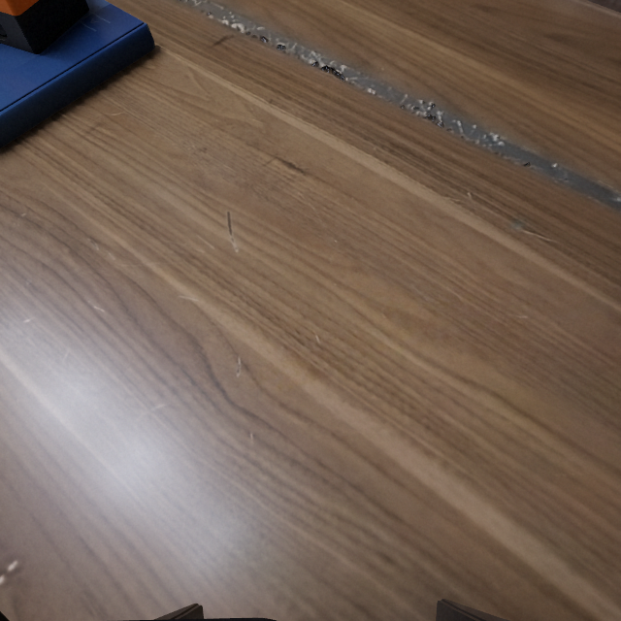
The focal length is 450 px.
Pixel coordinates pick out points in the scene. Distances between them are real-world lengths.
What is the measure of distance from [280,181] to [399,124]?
119mm

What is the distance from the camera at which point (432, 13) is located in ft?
1.516

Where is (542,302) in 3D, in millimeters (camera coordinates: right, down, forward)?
(157, -6, 305)

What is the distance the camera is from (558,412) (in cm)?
27.0

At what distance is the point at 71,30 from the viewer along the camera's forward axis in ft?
1.321

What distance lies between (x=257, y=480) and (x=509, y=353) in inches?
6.85

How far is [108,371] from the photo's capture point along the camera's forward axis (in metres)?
0.280

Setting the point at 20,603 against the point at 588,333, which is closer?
the point at 20,603

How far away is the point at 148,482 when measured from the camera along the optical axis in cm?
25.0

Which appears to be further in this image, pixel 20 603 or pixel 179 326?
pixel 179 326

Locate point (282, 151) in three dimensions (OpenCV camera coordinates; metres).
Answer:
(-0.023, -0.130, 0.369)

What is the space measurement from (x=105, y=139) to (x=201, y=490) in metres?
0.294

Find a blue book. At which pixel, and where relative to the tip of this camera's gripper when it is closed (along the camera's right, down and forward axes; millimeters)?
(64, 62), offset (-211, -305, 242)

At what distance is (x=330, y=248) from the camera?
1.064 feet

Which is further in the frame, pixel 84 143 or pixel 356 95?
pixel 356 95

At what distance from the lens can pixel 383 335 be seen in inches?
11.53

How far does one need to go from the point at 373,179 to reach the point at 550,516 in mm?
255

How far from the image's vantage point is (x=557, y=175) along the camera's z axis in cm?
35.9
